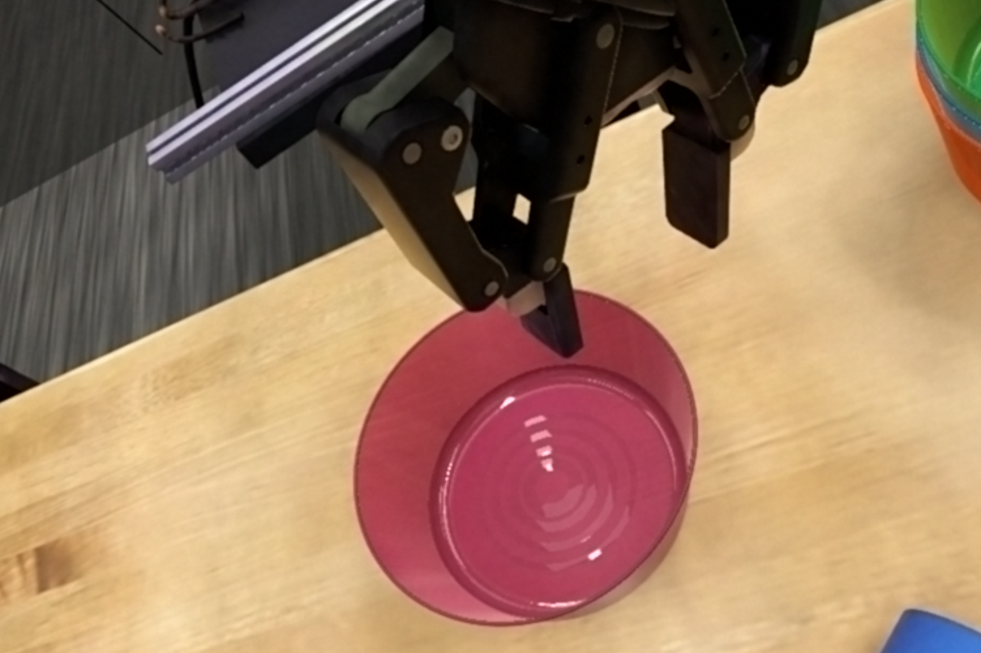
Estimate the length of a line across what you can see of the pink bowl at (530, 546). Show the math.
True size ≈ 12.0 cm
Edges: (353, 493), (697, 430)
Size in pixels = sqrt((697 - 353)^2 + (493 - 430)^2) = 350 px
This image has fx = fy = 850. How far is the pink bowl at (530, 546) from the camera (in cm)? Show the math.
Distance = focal length * true size / size in pixels = 850 * 12.0 / 350 = 29.1 cm
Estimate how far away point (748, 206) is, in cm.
33.1
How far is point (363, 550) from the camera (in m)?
0.342
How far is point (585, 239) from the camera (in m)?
0.359
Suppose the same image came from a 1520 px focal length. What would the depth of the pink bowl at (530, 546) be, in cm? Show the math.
Distance = focal length * true size / size in pixels = 1520 * 12.0 / 350 = 52.1 cm
